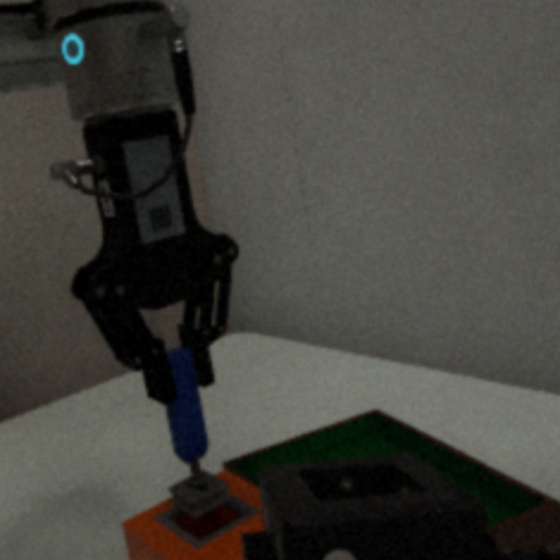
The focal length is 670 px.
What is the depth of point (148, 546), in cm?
35.0
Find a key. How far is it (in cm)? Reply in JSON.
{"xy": [184, 444], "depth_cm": 35.5}
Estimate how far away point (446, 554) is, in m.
0.154
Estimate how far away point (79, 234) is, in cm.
88.3
